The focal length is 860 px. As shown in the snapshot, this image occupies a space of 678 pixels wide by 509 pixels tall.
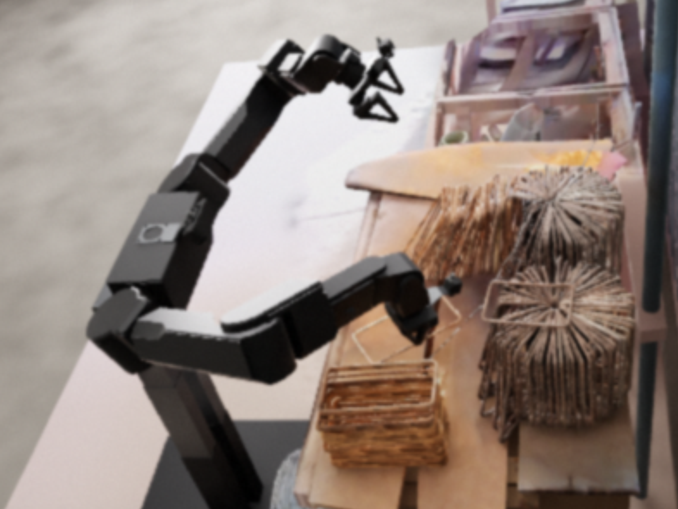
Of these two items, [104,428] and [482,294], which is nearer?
[482,294]

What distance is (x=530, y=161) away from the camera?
2.008 metres

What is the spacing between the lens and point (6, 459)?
9.936ft

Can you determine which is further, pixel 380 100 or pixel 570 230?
pixel 380 100

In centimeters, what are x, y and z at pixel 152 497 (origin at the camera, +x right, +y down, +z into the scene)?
(-52.3, 68.6, 246.3)

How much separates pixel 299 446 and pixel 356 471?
40.56 inches

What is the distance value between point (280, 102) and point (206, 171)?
268 mm

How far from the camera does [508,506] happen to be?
140.1cm

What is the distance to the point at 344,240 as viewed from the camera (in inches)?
139.03

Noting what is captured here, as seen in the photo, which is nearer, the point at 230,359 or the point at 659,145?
the point at 230,359

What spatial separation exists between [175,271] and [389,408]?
50.7cm

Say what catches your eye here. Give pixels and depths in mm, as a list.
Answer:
- blue-green pole (659, 188): 1646 mm

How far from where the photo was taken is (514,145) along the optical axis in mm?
2066

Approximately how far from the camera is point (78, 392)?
3.196 metres

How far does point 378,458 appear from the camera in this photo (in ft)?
4.783

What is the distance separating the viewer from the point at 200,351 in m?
1.350

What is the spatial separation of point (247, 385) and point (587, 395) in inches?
68.75

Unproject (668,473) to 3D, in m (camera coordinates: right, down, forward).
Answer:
(0.964, 0.642, 2.451)
